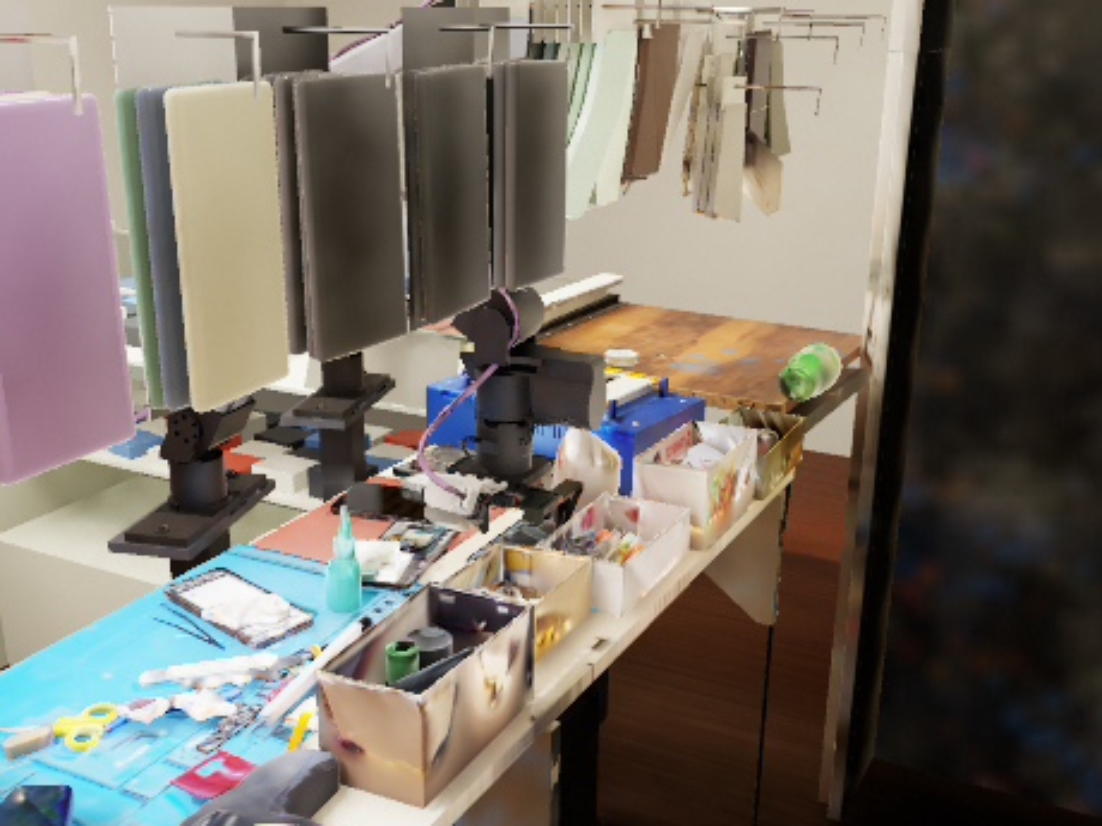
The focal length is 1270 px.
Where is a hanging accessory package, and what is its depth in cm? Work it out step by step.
Position in the image: (727, 120)
Edge pixels: (716, 220), (723, 76)
Span in pixels = sqrt((723 - 716)^2 + (220 - 76)^2) = 144 px
Real span: about 16.6 cm
Depth = focal length * real span / span in pixels = 1270 * 16.6 / 144 = 146.4 cm
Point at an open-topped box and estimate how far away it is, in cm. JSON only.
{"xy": [415, 736], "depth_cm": 91.8}
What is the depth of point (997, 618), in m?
2.243
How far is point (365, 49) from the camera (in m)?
1.699
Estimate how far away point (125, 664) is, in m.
1.137
